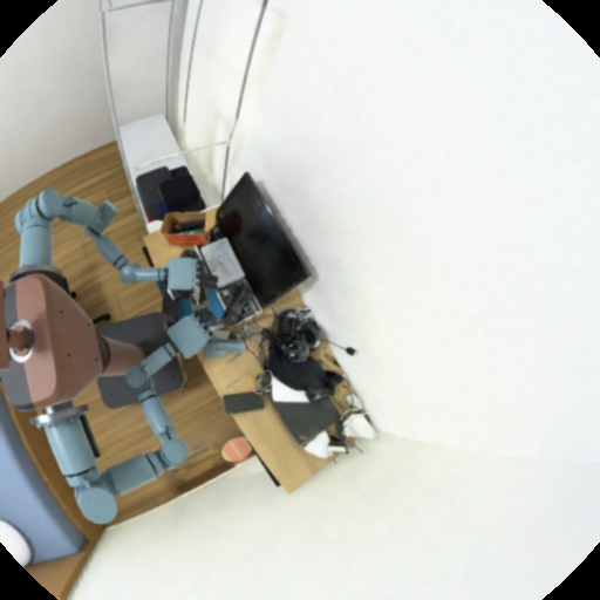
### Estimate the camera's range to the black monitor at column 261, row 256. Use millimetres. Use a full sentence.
Measured from the camera, the black monitor at column 261, row 256 is 989 mm away.

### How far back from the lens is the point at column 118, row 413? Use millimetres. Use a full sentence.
Seen from the camera, the point at column 118, row 413 lies at a depth of 1346 mm.

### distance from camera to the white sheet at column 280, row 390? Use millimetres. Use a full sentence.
The white sheet at column 280, row 390 has a depth from the camera of 981 mm.

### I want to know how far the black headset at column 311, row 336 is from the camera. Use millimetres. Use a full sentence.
The camera is separated from the black headset at column 311, row 336 by 1042 mm.

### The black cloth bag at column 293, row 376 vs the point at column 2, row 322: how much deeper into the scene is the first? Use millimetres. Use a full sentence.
The depth gap between the point at column 2, row 322 and the farther black cloth bag at column 293, row 376 is 762 mm.

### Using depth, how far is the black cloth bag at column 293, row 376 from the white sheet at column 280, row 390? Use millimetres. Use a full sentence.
The distance of the black cloth bag at column 293, row 376 from the white sheet at column 280, row 390 is about 75 mm.

